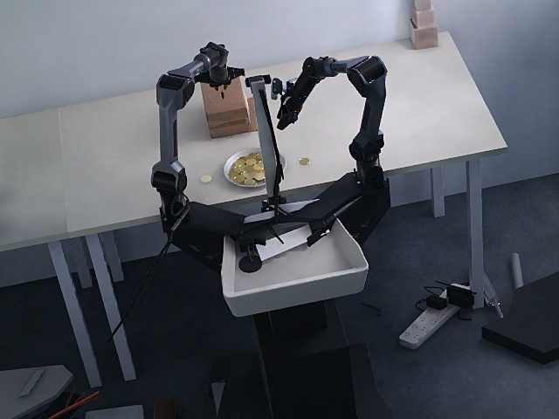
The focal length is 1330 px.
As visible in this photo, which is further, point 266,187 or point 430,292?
point 430,292

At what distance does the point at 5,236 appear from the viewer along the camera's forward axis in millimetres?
4099

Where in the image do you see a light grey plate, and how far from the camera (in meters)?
(228, 163), 4.238 meters

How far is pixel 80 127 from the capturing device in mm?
4507

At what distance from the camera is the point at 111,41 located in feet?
14.722

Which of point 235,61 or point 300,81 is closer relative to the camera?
point 300,81

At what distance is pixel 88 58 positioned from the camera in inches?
177.61

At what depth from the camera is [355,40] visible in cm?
466.0

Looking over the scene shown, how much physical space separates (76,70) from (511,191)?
1753mm

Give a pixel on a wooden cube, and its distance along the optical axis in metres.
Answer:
(428, 16), 4.560 metres

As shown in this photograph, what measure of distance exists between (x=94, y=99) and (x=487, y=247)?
1.536m

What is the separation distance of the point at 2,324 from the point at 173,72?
1474 millimetres

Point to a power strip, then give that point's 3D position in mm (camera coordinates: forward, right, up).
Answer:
(436,313), at (4646, 547, -364)

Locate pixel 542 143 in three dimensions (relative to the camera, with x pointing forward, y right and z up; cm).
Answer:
(510.3, 100.9, 25.3)

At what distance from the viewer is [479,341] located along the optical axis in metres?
4.566

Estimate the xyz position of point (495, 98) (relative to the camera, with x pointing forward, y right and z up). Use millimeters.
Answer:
(4927, 800, 412)

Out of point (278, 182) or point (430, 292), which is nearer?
point (278, 182)

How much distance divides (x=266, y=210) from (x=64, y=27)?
1003 mm

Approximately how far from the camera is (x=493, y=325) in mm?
4535

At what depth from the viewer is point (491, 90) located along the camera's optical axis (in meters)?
4.901
